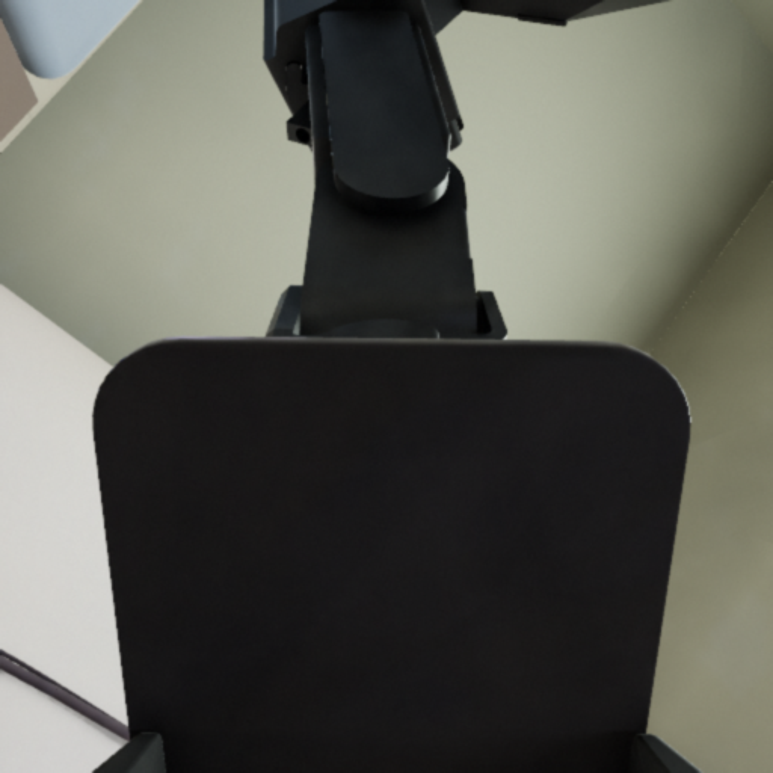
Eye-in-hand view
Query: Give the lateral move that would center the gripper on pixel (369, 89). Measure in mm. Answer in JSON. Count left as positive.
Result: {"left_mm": 10}
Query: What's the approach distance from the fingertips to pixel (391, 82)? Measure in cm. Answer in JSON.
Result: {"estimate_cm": 24.7}
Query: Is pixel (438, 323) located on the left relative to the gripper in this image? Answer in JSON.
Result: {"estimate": false}
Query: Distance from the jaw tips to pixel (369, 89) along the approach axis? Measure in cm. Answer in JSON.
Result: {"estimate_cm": 24.1}
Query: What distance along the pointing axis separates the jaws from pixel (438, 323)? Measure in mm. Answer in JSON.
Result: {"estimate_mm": 145}
